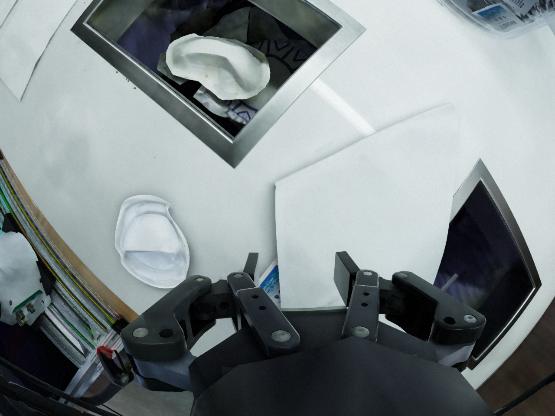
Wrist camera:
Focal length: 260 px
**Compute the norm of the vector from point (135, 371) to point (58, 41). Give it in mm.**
about 372 millimeters

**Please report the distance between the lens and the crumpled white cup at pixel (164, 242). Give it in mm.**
about 217 millimeters

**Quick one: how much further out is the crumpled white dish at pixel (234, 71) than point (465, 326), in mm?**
about 263 millimeters

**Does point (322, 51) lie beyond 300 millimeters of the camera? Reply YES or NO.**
NO

